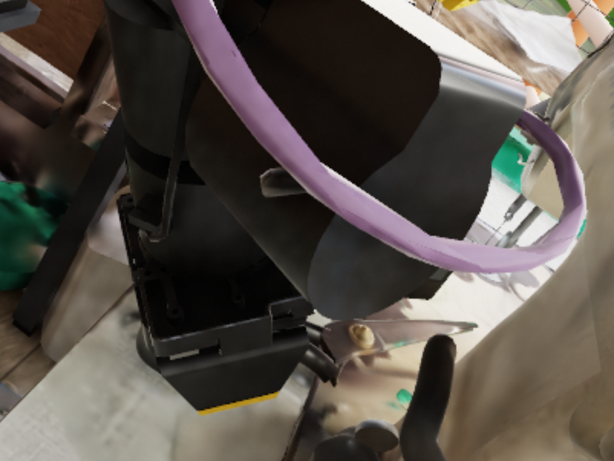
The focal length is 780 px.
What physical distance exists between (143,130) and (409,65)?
0.10 meters

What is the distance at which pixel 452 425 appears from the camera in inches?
13.03

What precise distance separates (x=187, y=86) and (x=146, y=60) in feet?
0.05

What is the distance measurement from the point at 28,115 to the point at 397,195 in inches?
52.18

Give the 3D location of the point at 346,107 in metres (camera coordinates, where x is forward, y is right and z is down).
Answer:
(0.179, 0.009, -0.028)

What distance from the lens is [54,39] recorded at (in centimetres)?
141.0

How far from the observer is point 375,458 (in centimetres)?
36.5

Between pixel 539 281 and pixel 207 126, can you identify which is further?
pixel 539 281

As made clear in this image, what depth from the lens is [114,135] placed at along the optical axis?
1097mm

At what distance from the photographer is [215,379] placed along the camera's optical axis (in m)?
0.31

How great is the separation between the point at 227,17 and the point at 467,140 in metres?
0.07

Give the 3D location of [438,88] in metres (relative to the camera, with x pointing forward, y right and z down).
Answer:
(0.164, 0.027, -0.030)

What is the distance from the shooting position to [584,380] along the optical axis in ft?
0.90

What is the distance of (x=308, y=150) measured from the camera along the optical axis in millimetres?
144

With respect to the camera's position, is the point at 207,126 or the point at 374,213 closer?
the point at 374,213

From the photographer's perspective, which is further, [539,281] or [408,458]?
[539,281]

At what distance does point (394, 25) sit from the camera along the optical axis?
0.17m
